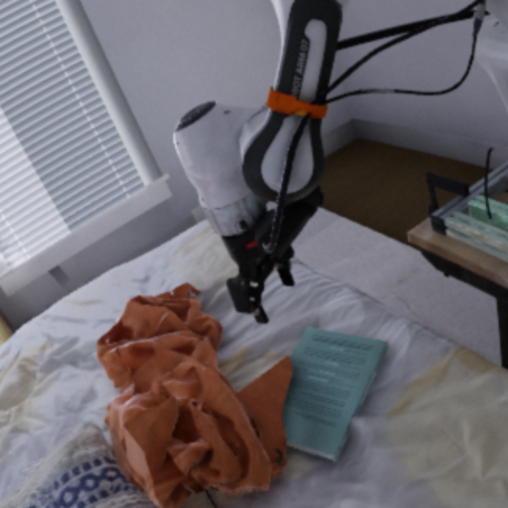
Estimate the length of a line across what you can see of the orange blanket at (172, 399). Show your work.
Actual size: about 34.1 cm
Opposite edges: (107, 414), (292, 373)
Size in the image = sqrt((292 - 107)^2 + (414 - 373)^2) = 189 px
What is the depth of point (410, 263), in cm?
207.7
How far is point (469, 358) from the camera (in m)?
0.769
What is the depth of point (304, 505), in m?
0.680
